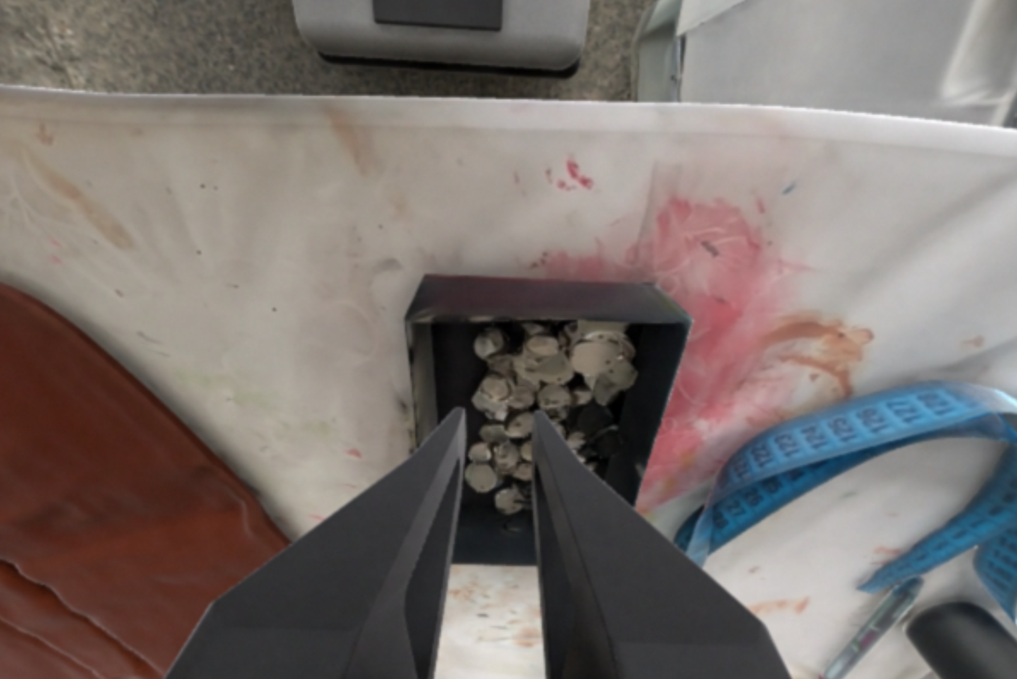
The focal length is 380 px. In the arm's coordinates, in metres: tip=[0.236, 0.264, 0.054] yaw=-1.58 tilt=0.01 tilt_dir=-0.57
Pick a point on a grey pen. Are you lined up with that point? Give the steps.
Grey pen: at (875, 623)
Going straight down, the gripper lands at: (501, 366)
Error right in the picture ~ 0.234 m
Error up in the picture ~ -0.179 m
Picture right, in the arm's axes = (cos(yaw), sin(yaw)) = (cos(-1.58), sin(-1.58)) = (-0.009, -1.000)
Picture up, in the arm's axes = (-sin(yaw), cos(yaw)) = (1.000, -0.009)
Move = error right * picture right + error up * picture up = 0.234 * (-0.009, -1.000) + (-0.179) * (1.000, -0.009) = (-0.181, -0.232) m
New position = tip + move = (0.236, 0.264) + (-0.181, -0.232) = (0.055, 0.032) m
Distance to move = sqrt((-0.181)**2 + (-0.232)**2) = 0.294 m
Lined up (within 0.02 m)? 0.294 >= 0.02, so no
